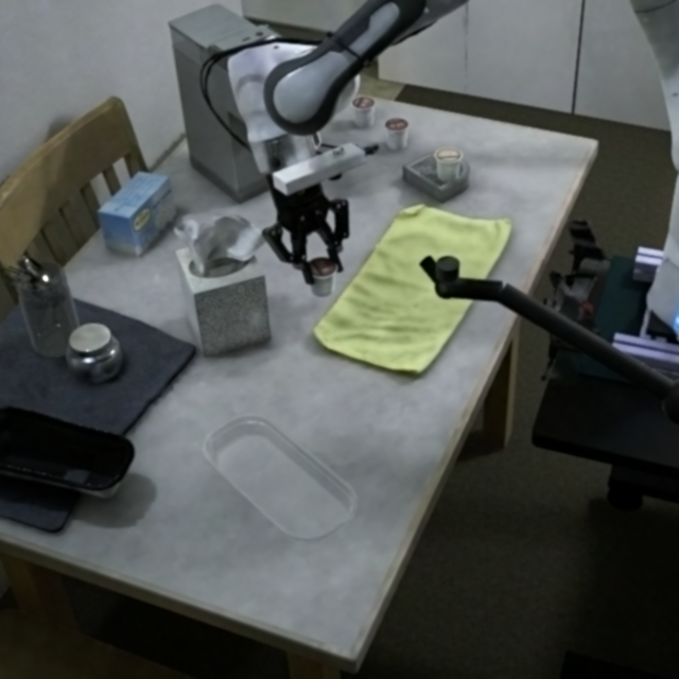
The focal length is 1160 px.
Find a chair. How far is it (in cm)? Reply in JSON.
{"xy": [11, 205], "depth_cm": 190.0}
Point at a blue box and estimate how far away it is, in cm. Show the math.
Location: (139, 222)
Edges: (105, 245), (170, 183)
Size in the image = sqrt((170 - 105)^2 + (245 - 183)^2) = 90 px
True size ≈ 15.6 cm
Distance = focal length * true size / size in the image = 1160 * 15.6 / 90 = 201.1 cm
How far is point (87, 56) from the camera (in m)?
2.12
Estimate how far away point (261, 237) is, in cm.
175.4
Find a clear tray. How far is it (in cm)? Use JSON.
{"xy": [301, 497], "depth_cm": 157.9}
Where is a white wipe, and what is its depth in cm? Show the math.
Location: (246, 234)
Edges: (188, 249), (256, 227)
Size in the image = sqrt((256 - 188)^2 + (249 - 227)^2) = 71 px
True size ≈ 10.7 cm
Distance = focal length * true size / size in the image = 1160 * 10.7 / 71 = 174.8 cm
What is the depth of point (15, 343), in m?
1.82
